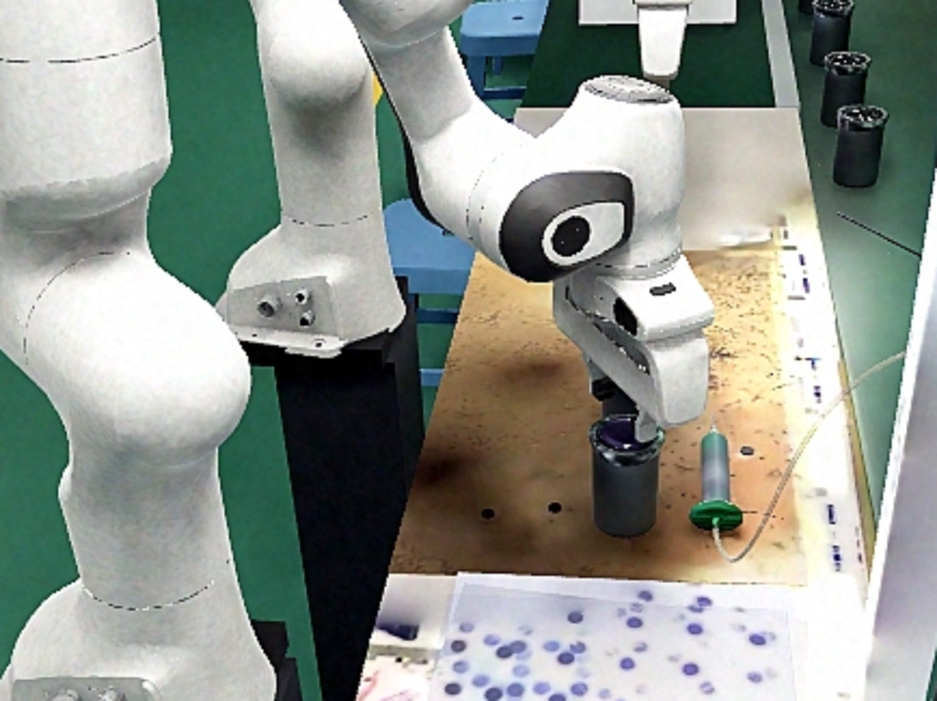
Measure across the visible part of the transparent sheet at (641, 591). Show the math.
Physical size ≈ 28.5 cm
Endpoints: (458, 577), (792, 603)
Apparent size = √((792 - 458)² + (603 - 577)²) = 335 px
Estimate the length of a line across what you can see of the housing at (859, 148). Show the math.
Physical size ≈ 10.8 cm
Endpoints: (856, 187), (864, 106)
Apparent size = √((864 - 856)² + (187 - 106)²) = 81 px
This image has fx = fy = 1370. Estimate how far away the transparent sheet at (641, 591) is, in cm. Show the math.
Distance from the camera = focal length · physical size / apparent size = 1370 · 28.5 / 335 = 116.6 cm
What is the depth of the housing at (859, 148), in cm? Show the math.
Distance from the camera = focal length · physical size / apparent size = 1370 · 10.8 / 81 = 182.7 cm
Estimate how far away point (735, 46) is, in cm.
229.2
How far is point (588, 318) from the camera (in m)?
1.161
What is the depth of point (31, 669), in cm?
102.3
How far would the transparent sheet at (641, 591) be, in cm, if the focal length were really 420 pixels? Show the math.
Distance from the camera = focal length · physical size / apparent size = 420 · 28.5 / 335 = 35.7 cm
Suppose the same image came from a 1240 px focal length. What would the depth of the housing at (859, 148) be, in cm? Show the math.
Distance from the camera = focal length · physical size / apparent size = 1240 · 10.8 / 81 = 165.3 cm
